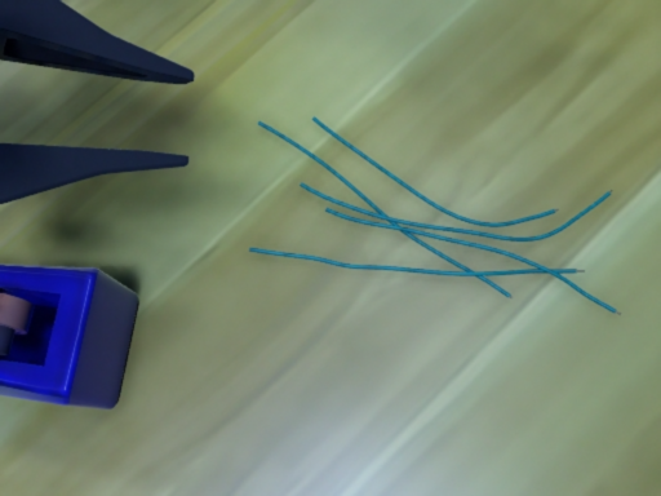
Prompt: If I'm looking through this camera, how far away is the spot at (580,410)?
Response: 0.349 m.

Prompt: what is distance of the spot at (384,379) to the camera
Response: 0.358 m.

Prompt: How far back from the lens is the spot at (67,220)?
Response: 0.390 m.

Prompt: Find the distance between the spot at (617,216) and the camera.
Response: 0.373 m.

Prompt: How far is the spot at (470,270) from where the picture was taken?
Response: 0.367 m.

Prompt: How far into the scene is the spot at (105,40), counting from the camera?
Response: 0.218 m.

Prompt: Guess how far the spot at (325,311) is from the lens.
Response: 0.369 m.

